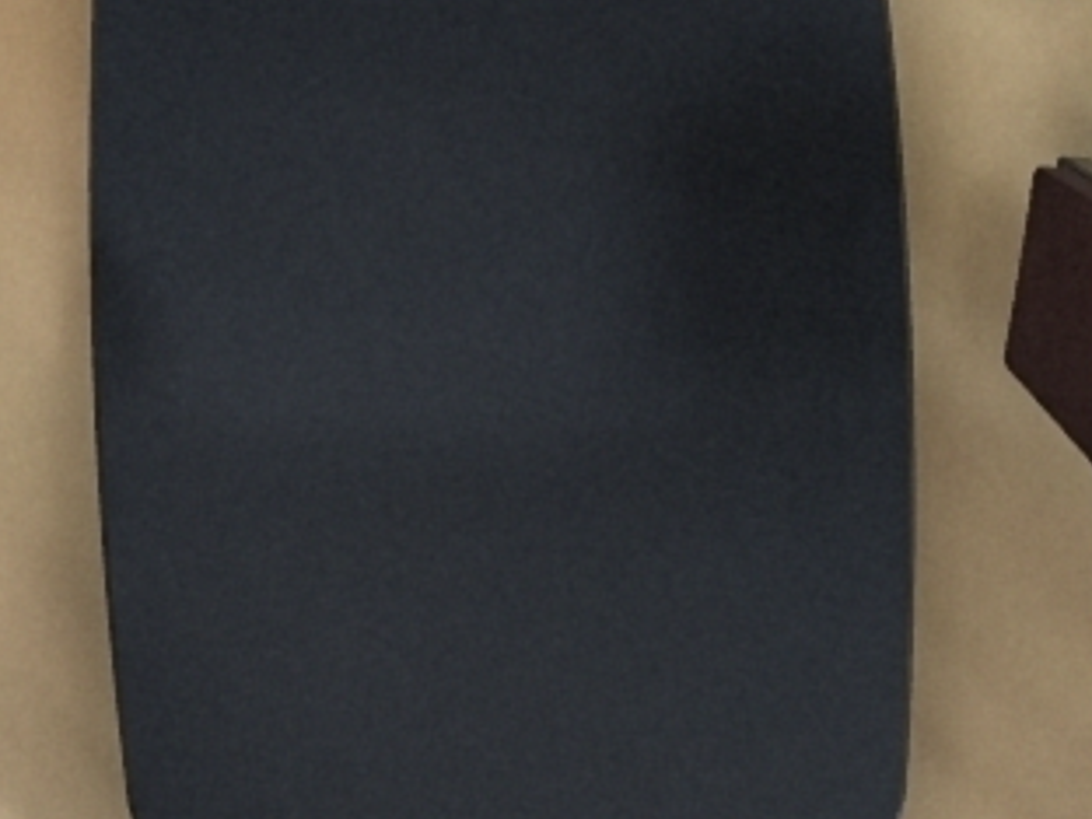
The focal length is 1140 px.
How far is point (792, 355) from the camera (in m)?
0.11
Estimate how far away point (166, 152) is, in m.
0.11
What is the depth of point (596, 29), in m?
0.11
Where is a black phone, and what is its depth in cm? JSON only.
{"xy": [488, 575], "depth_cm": 11.5}
